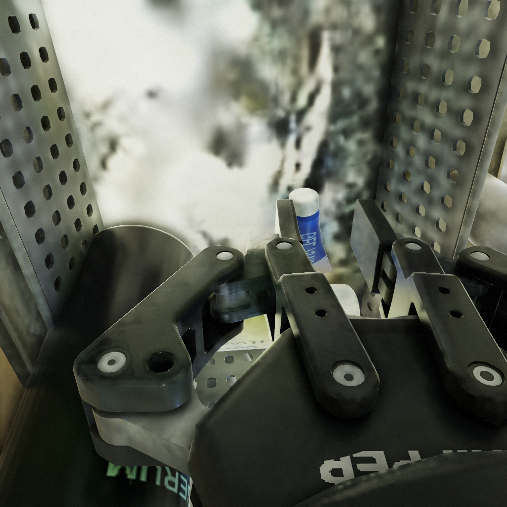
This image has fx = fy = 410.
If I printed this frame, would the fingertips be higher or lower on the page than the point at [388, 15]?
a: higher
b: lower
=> b
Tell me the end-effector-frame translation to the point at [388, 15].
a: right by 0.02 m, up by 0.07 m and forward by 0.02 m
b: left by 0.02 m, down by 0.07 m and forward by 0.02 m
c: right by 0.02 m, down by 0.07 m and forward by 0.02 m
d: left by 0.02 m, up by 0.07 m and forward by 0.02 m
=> a
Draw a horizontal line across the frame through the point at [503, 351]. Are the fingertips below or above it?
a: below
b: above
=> b
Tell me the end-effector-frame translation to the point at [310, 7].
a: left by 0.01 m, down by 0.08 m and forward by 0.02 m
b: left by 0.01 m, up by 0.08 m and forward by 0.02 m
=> b
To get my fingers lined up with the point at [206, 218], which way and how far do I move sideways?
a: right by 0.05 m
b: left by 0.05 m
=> b
